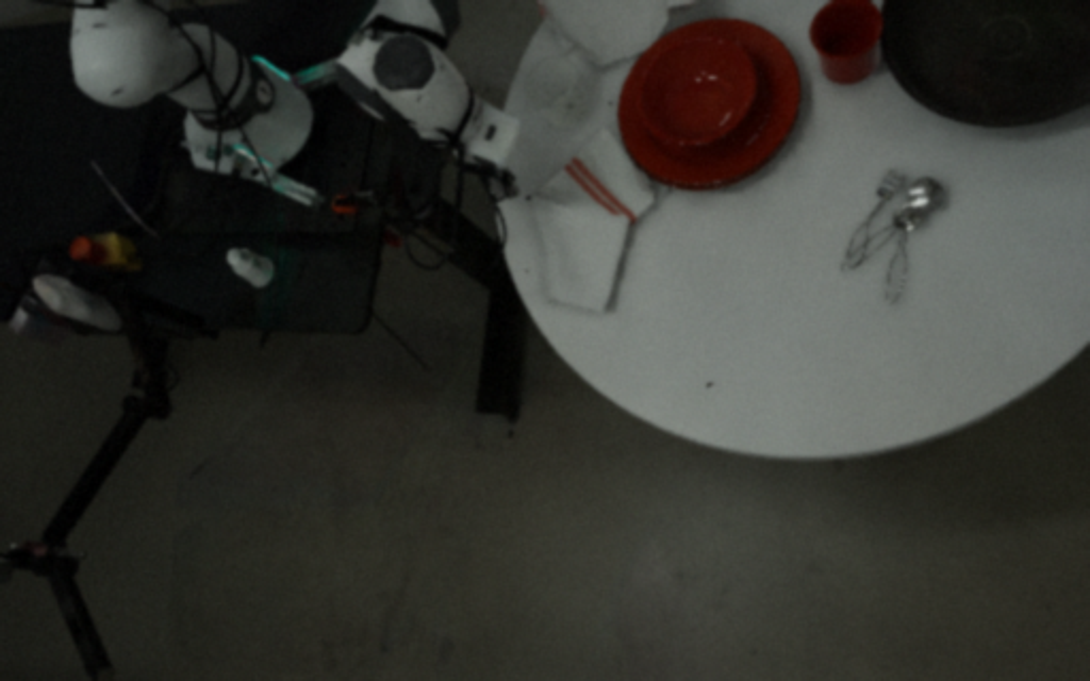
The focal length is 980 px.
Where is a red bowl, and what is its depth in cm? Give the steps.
Position in the image: (671, 86)
Edges: (638, 90), (755, 90)
Size in the image = 755 − 638 = 117 px
True size ≈ 16.3 cm
Depth = focal length × true size / size in the image = 980 × 16.3 / 117 = 136.5 cm
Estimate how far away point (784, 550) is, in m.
1.93
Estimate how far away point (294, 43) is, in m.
1.66
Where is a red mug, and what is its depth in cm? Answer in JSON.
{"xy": [848, 35], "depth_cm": 136.4}
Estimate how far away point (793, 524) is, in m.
1.93
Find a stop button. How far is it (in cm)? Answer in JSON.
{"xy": [94, 254], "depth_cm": 160.0}
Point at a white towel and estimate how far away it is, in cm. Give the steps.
Position in the image: (605, 181)
Edges: (546, 291), (623, 145)
Size in the image = √((623 − 546)² + (291 − 145)²) = 165 px
True size ≈ 23.9 cm
Depth = focal length × true size / size in the image = 980 × 23.9 / 165 = 142.0 cm
